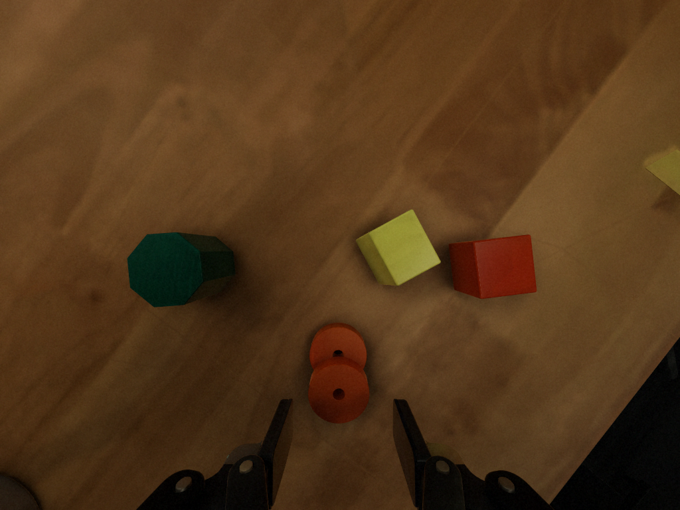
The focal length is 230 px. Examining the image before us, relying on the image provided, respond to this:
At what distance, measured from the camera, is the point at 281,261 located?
15.7cm

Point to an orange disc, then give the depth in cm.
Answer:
[326, 392], 13.8 cm

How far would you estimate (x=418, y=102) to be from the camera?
0.156 meters

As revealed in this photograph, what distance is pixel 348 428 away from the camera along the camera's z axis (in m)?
0.159

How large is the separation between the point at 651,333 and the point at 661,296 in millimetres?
26

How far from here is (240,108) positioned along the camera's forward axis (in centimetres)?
15.5

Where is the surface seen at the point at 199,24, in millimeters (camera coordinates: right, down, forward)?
(-92, -152, 153)

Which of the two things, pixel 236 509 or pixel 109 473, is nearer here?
pixel 236 509

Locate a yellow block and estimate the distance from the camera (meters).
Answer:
[400,259], 0.129 meters

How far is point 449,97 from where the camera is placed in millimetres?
156

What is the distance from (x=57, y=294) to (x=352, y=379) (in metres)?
0.203

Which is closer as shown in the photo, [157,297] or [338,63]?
[157,297]

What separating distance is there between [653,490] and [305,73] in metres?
1.595

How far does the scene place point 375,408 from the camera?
0.159 meters

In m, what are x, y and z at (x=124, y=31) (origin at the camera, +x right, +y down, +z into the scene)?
(-0.141, -0.147, 0.153)

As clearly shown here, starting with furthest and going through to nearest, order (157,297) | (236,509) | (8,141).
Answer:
(8,141) → (157,297) → (236,509)

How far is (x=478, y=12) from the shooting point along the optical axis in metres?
0.155

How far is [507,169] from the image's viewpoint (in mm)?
157

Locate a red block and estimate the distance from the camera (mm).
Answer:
[499,269], 129 mm

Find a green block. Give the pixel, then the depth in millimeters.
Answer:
[163, 269], 118 millimeters

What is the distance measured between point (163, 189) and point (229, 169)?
4.6 centimetres
